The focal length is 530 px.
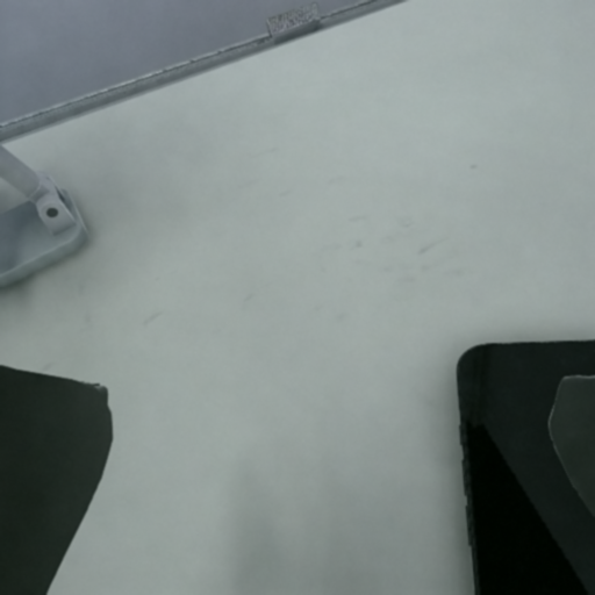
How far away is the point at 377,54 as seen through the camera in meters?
0.378

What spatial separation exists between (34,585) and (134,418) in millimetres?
137

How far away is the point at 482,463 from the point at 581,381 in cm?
7.5

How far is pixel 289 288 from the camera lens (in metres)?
0.239

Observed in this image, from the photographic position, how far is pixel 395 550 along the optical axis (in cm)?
15.6

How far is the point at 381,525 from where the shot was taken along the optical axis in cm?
16.2

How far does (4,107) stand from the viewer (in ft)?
1.546

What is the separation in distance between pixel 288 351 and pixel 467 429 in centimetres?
7.7

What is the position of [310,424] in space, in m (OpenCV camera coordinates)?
(0.005, 0.045, 0.190)

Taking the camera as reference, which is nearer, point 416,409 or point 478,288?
point 416,409

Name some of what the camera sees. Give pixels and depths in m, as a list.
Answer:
- white phone stand (55, 220): 0.289 m

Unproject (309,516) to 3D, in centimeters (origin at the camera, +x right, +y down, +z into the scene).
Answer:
(0.4, 6.9, 16.9)

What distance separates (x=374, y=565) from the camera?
0.155 metres

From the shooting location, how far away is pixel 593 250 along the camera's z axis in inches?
8.50

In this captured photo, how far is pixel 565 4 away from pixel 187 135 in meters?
0.274

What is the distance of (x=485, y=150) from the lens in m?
0.276

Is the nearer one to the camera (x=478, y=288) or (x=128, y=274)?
(x=478, y=288)

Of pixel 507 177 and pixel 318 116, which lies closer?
pixel 507 177
